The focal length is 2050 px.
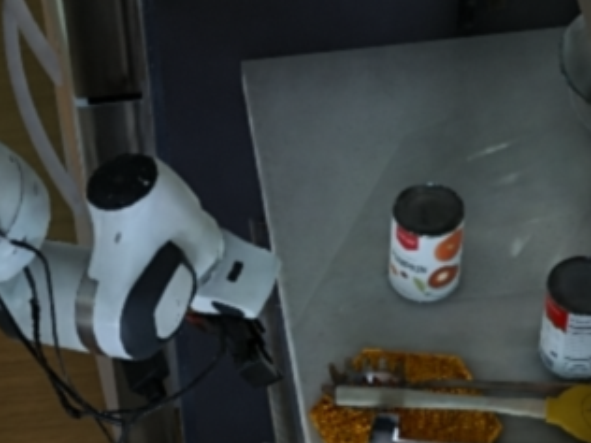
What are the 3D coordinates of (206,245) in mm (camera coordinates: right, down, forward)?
(-83, 23, 1906)

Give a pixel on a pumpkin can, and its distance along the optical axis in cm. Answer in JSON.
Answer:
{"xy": [423, 234], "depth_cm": 208.5}

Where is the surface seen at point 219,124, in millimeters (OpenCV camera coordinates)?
(-91, -117, 2481)

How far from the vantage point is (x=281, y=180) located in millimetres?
2283

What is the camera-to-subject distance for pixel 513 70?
2388mm

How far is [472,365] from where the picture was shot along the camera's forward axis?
2.111m

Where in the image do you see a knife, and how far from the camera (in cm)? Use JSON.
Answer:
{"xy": [462, 19], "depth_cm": 237.6}

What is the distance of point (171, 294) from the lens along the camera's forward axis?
1836 millimetres

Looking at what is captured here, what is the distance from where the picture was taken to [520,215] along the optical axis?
7.357ft

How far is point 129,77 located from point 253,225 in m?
0.241

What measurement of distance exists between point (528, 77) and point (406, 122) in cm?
15.9

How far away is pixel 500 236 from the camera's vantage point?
222.4 cm

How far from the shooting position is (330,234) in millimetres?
2230

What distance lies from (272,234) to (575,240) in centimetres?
32.9

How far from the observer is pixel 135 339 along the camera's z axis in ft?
5.968

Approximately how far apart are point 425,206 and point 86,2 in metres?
0.483
